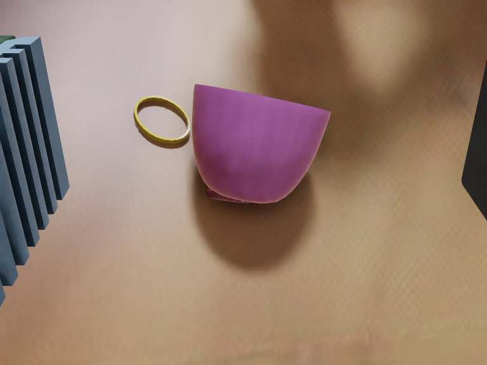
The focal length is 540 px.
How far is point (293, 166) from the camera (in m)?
0.138
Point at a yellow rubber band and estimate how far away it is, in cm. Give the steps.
Position in the image: (158, 139)
Opposite edges: (135, 106), (188, 133)
Size in pixels = sqrt((188 - 135)^2 + (133 - 106)^2) = 59 px
Physical size ≈ 1.8 cm
Distance from the camera = focal length * physical size / size in pixels = 540 * 1.8 / 59 = 16.5 cm
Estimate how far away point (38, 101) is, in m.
0.075
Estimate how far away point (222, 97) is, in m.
0.132
